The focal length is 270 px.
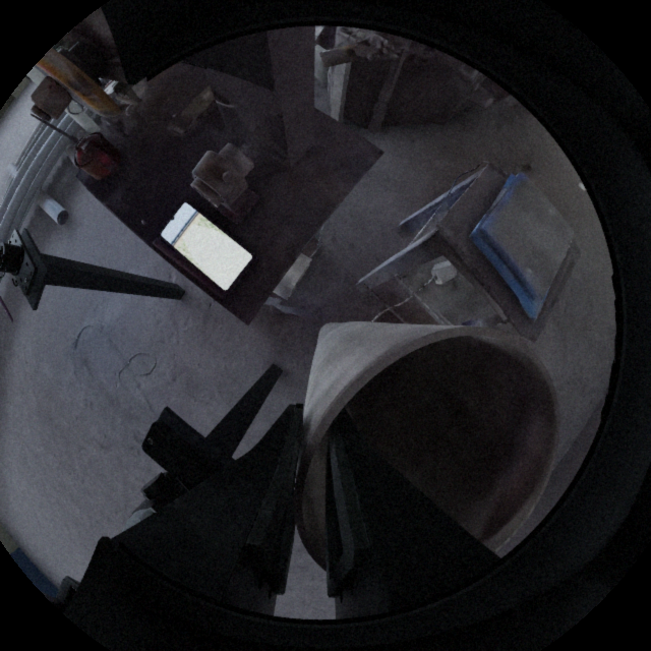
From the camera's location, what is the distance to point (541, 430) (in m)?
0.083

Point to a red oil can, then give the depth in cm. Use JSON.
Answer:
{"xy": [99, 160], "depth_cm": 26.7}

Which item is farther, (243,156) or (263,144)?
(263,144)

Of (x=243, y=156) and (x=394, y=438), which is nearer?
(x=394, y=438)

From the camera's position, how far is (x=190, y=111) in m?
0.349

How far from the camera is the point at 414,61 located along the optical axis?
2.188 feet

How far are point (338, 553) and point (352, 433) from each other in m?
0.040

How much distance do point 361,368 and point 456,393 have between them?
130 millimetres

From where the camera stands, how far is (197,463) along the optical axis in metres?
0.318

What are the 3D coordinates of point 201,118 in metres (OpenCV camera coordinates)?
(-0.228, -0.382, 0.356)

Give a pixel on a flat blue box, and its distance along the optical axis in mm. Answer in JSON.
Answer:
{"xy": [513, 246], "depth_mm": 394}

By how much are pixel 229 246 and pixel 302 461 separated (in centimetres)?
37.7

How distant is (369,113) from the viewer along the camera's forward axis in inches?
40.76

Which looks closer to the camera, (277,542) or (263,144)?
(277,542)

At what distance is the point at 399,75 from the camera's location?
0.760 m

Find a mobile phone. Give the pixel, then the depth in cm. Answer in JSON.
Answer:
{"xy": [188, 238], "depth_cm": 37.2}

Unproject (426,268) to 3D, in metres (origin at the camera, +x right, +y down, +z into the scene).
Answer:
(0.312, -0.177, 0.776)

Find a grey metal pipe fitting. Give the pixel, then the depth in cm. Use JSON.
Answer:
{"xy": [205, 171], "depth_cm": 26.0}

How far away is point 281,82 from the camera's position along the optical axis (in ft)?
0.652

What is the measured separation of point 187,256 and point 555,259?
0.687 m

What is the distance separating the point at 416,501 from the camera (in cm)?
4.0
